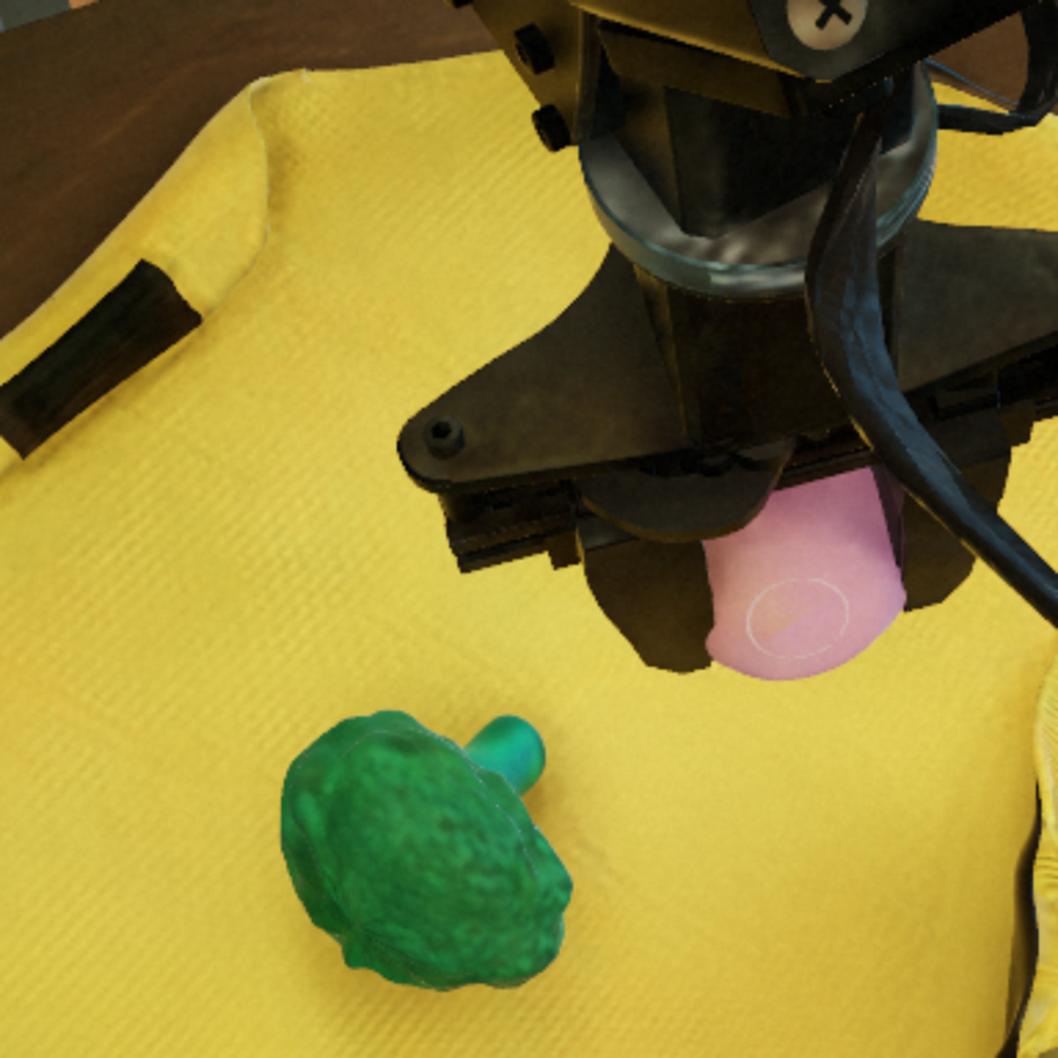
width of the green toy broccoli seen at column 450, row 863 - 47 mm.
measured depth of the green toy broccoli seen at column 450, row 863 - 284 mm.
